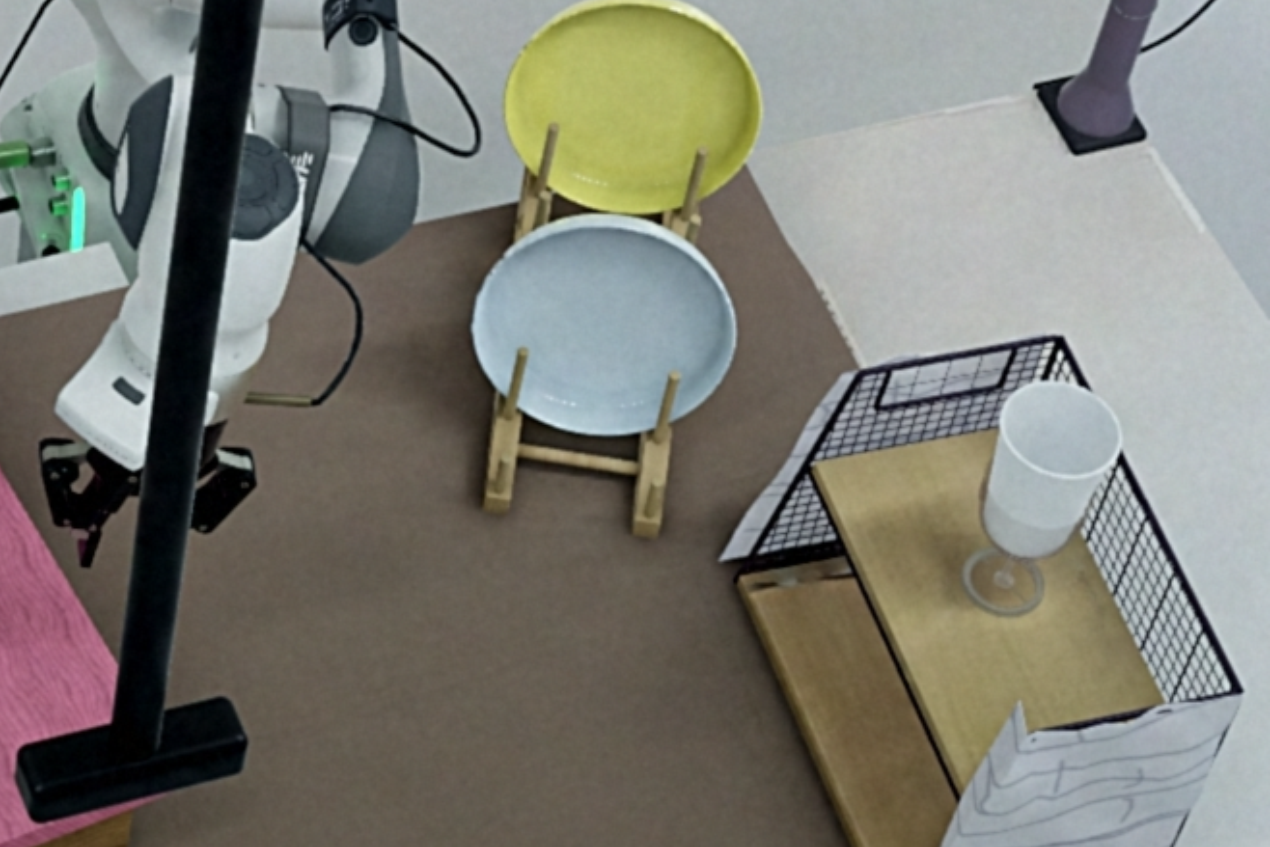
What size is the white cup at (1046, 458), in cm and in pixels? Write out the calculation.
Real size ~ 9.4 cm
Opposite edges: (1016, 518), (1082, 388)
Size in pixels = sqrt((1082 - 1016)**2 + (518 - 388)**2) = 146 px
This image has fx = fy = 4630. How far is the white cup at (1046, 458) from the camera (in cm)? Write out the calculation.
Depth = focal length * real size / size in pixels = 4630 * 9.4 / 146 = 298.1 cm
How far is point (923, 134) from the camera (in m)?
3.529
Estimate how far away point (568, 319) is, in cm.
324.6
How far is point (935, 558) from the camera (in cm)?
309.8
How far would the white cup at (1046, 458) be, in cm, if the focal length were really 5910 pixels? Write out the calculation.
Depth = focal length * real size / size in pixels = 5910 * 9.4 / 146 = 380.5 cm
